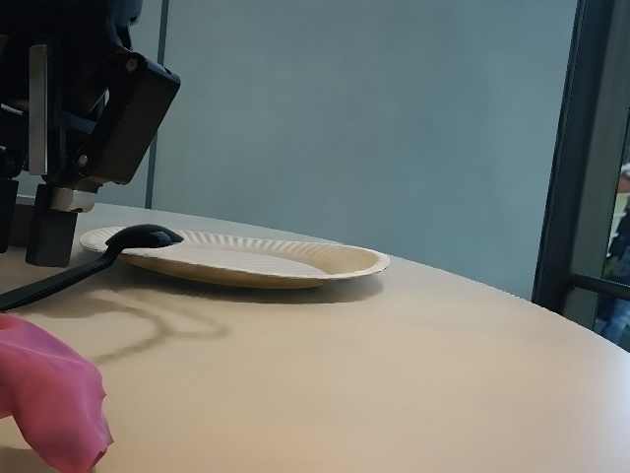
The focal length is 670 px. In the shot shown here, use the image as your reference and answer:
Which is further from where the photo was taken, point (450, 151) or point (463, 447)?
point (450, 151)

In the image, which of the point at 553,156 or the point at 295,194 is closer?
the point at 295,194

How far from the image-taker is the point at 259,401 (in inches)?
9.44

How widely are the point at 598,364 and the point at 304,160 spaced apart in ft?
3.213

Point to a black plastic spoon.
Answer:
(21,299)

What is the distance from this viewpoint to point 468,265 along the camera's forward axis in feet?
5.078

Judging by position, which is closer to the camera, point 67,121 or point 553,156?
point 67,121

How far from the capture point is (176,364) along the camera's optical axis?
26.9 centimetres

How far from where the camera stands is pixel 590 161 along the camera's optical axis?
170.0cm

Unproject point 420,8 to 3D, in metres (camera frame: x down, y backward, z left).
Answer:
(-0.466, -1.360, -0.216)

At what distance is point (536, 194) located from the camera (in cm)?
162.3

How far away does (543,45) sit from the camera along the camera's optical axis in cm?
155.1

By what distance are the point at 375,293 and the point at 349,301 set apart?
0.040 m

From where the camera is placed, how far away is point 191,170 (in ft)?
3.855

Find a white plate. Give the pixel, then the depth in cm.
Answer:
(346, 260), 52.0 cm

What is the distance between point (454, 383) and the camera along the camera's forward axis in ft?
0.935

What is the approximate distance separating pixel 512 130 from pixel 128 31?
4.443ft

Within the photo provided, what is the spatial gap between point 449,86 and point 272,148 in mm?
442

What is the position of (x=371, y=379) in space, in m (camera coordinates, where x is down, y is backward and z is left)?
(0.060, -0.278, -0.024)
